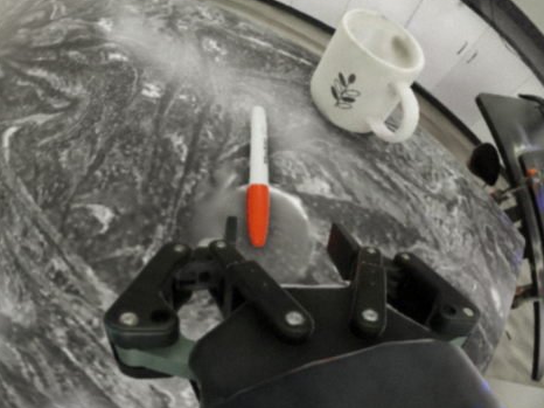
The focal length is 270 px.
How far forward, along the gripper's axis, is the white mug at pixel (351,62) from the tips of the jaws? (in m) Around 0.067 meters
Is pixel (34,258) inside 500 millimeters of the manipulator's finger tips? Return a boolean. True
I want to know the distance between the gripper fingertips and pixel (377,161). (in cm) Around 16.8 centimeters
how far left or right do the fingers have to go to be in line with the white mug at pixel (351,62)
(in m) Right by 0.068 meters
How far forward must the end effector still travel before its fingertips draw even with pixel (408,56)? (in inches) Around 3.5 inches
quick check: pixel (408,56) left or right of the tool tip Right
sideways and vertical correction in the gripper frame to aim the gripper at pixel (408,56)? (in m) Right by 0.145 meters / up by 0.146 meters
